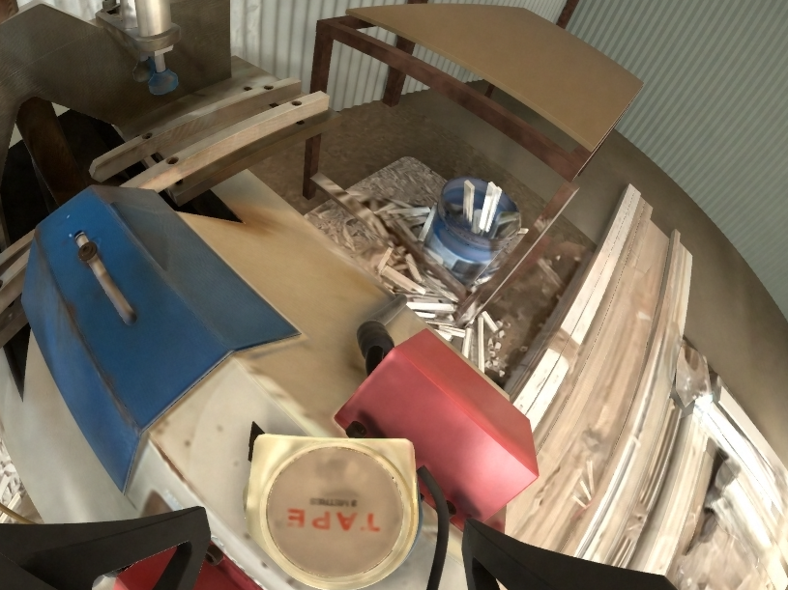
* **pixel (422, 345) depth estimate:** 8.0 inches
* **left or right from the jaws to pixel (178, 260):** left
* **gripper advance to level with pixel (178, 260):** 4.0 inches
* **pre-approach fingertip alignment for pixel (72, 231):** 7.3 inches left, 4.8 inches up
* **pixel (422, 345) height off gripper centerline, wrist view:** 2.0 inches up
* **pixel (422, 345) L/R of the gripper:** right
